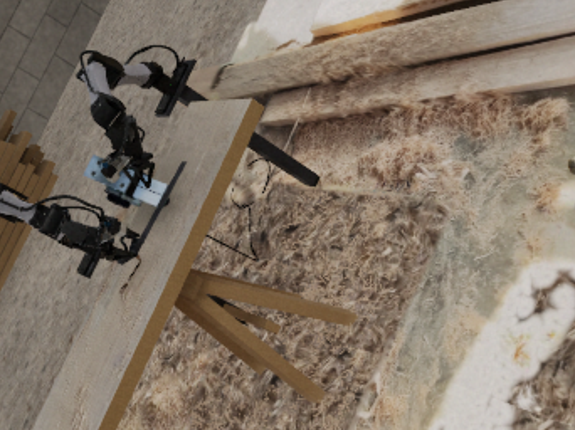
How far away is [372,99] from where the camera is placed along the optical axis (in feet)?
9.534

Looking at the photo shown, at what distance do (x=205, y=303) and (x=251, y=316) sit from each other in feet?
0.878

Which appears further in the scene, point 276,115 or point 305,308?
point 276,115

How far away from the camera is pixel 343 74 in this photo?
3.121m

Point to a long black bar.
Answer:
(140, 242)

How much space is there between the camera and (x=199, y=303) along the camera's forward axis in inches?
85.71

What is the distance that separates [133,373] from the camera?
2014 mm

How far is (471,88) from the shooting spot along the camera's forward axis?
2534mm

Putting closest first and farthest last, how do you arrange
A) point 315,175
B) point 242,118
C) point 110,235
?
point 110,235 < point 242,118 < point 315,175

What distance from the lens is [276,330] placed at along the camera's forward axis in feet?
7.768

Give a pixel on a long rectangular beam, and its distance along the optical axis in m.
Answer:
(363, 12), 3.164 m

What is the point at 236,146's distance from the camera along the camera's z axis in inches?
84.79

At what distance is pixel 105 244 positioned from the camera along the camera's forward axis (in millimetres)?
2036

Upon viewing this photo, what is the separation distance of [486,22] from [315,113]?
2.817 ft

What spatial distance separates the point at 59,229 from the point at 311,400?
3.395ft

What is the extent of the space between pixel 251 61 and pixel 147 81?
1247 mm

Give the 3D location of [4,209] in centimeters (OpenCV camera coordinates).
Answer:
(-81.3, -1.7, 209.1)

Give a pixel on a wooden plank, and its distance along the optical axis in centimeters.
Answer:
(555, 19), 230.3 centimeters

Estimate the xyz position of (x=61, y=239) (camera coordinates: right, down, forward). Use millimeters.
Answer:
(-737, 79, 2377)

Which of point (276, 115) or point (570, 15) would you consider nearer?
point (570, 15)
